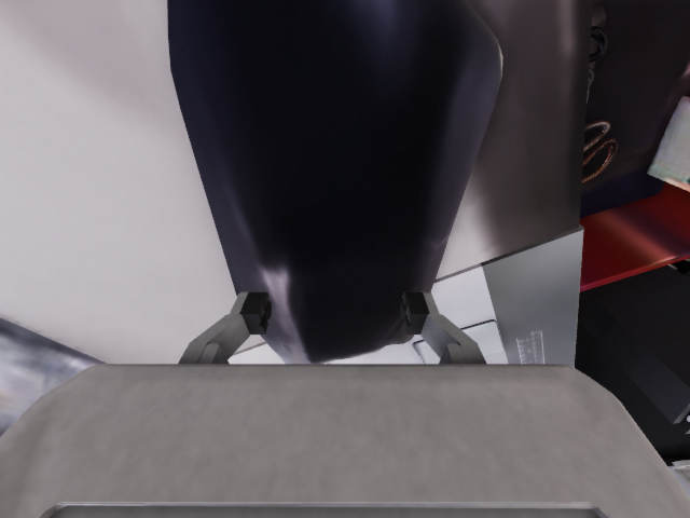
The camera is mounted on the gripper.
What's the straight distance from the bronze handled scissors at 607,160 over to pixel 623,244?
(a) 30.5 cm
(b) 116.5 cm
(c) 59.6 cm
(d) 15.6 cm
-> d
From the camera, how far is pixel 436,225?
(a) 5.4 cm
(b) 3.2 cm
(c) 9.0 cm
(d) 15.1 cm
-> d
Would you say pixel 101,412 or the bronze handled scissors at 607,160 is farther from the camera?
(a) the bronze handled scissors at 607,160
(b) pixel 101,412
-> a
